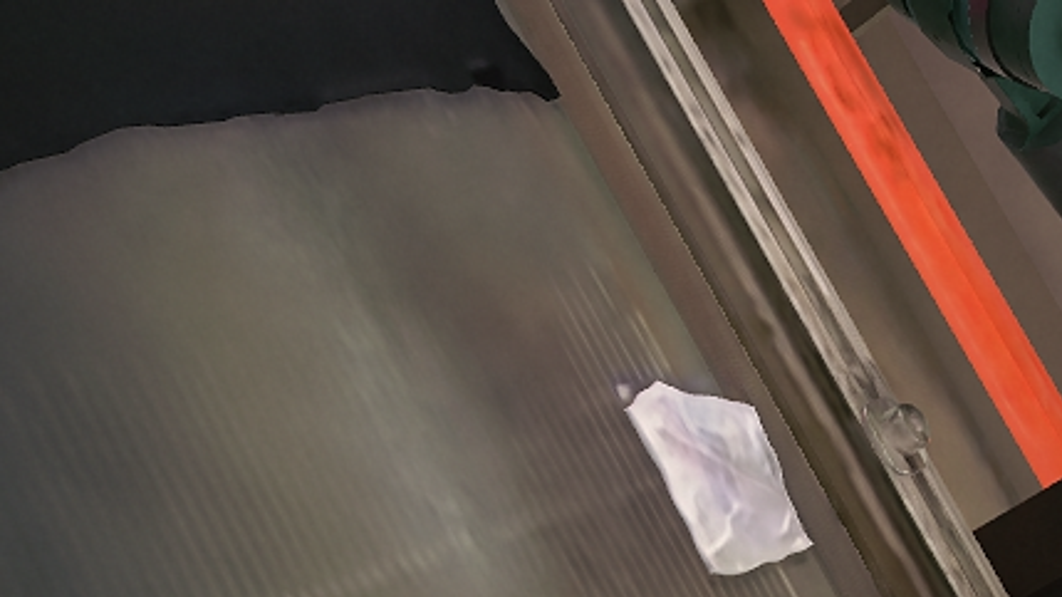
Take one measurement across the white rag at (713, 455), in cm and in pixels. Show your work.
Real size ≈ 11.0 cm
Endpoints: (680, 391), (768, 562)
Size in the image = √((768 - 680)² + (562 - 391)²) = 192 px
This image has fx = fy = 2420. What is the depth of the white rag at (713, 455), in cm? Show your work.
Depth = focal length × real size / size in the image = 2420 × 11.0 / 192 = 138.6 cm
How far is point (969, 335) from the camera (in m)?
2.285
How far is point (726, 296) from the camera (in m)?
1.488
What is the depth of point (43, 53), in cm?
115.4
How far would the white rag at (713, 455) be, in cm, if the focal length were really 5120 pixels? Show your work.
Depth = focal length × real size / size in the image = 5120 × 11.0 / 192 = 293.3 cm
